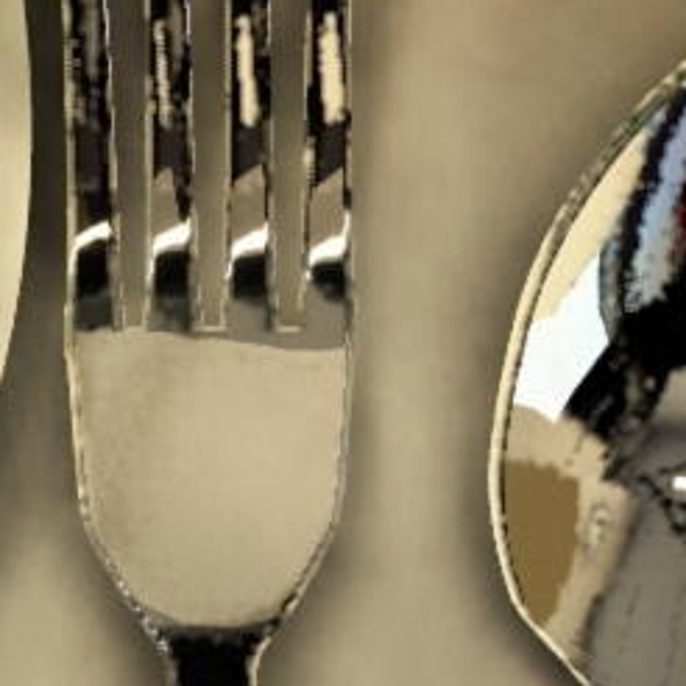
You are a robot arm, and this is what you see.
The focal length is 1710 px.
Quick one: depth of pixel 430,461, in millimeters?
148 millimeters
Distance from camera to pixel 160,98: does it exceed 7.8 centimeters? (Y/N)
Y
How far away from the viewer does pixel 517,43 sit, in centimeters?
14.2 centimeters
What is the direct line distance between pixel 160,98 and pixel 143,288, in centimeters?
1.7 centimeters
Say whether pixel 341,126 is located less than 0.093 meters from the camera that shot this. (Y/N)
N
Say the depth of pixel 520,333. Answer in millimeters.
134 millimeters
